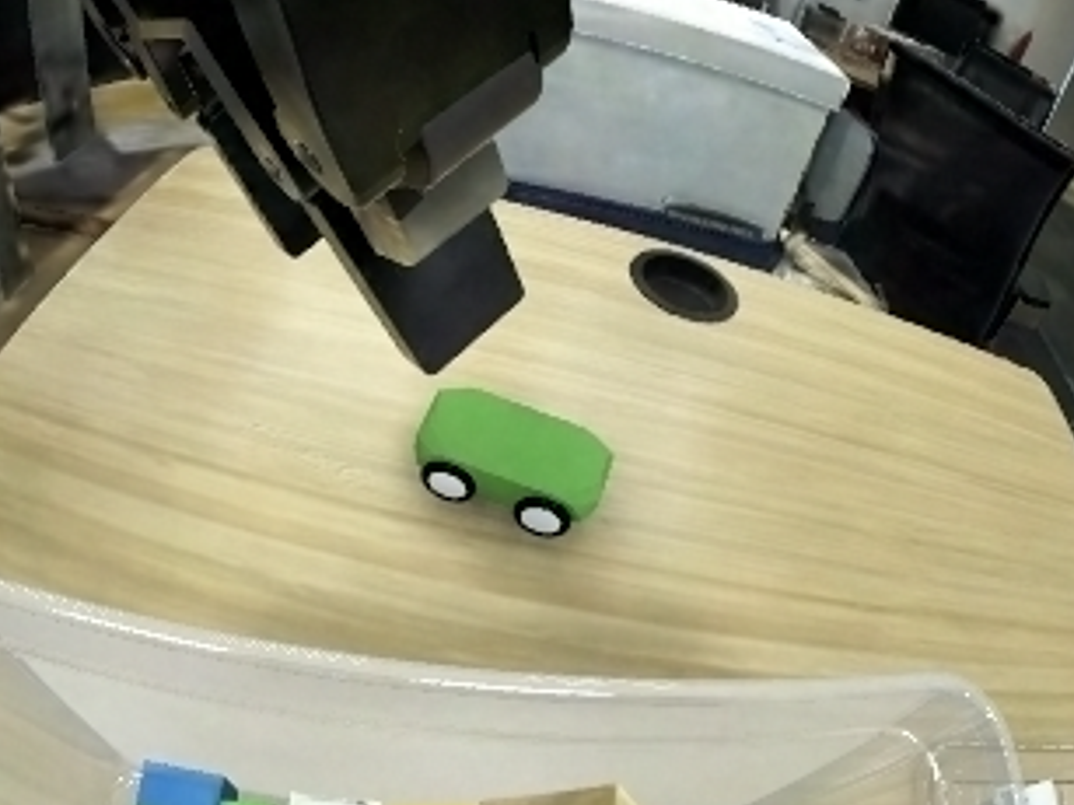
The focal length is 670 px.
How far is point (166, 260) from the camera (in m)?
0.432
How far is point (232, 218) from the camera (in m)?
0.479
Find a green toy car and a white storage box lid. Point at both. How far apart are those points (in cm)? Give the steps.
Green toy car: at (547, 456), depth ~ 33.1 cm
White storage box lid: at (680, 22), depth ~ 62.0 cm
Difference across the image ~ 46.5 cm
Depth difference = 62.0 - 33.1 = 28.9 cm
Distance = sqrt(difference across the image**2 + depth difference**2) = sqrt(46.5**2 + 28.9**2) = 54.7 cm
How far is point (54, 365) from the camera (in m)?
0.349
